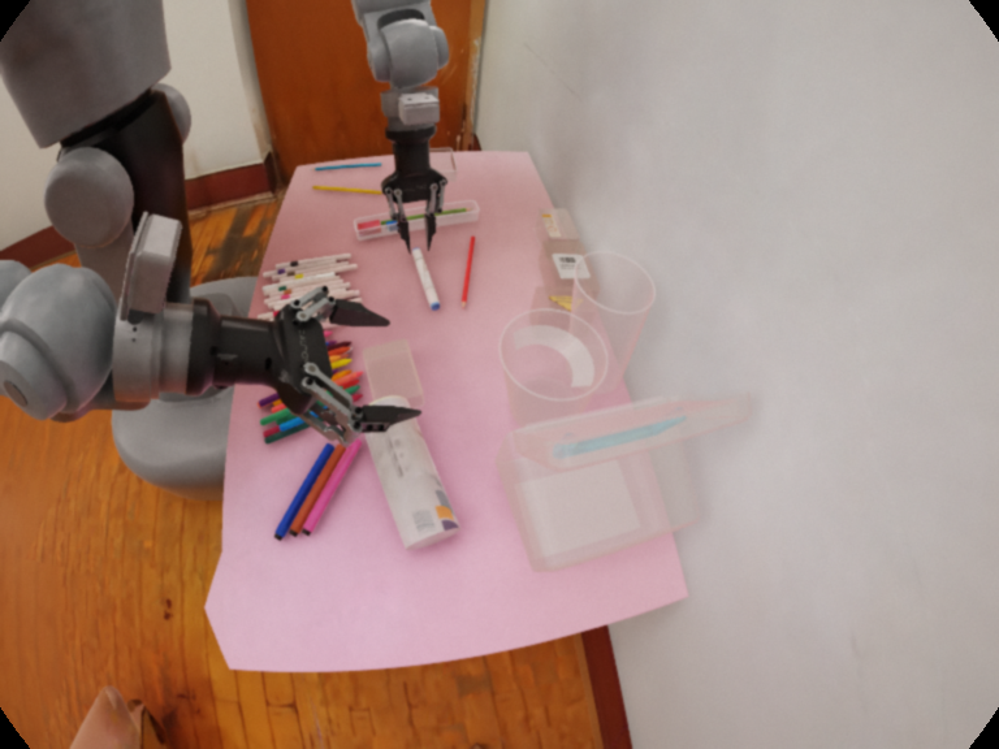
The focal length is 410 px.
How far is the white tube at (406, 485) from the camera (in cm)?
43.2
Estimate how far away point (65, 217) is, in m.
0.285
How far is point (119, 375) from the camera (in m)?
0.173
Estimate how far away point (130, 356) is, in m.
0.176
